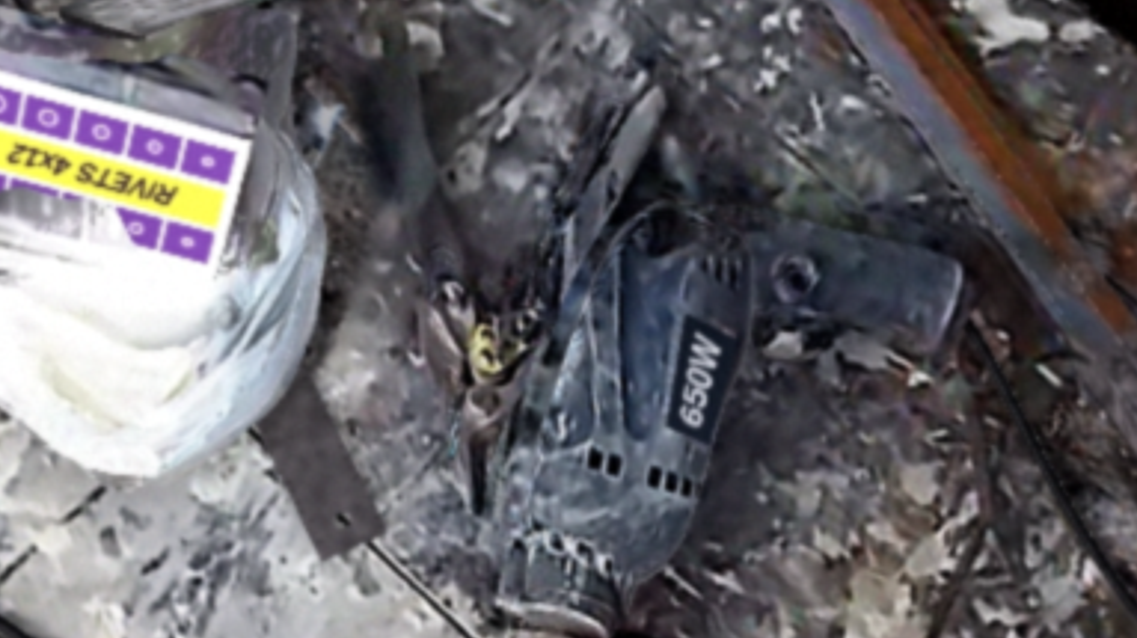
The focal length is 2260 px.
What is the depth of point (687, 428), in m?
0.95
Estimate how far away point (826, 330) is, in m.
1.02
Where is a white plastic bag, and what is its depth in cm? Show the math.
Location: (111, 366)
Edges: (70, 36), (142, 488)
Apparent size = sqrt((142 - 70)**2 + (488 - 36)**2) = 458 px
True size ~ 18.9 cm
Distance from the camera = focal length * true size / apparent size = 2260 * 18.9 / 458 = 93.3 cm
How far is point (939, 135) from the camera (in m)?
1.09
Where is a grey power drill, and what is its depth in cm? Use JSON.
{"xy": [613, 399], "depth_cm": 95.2}
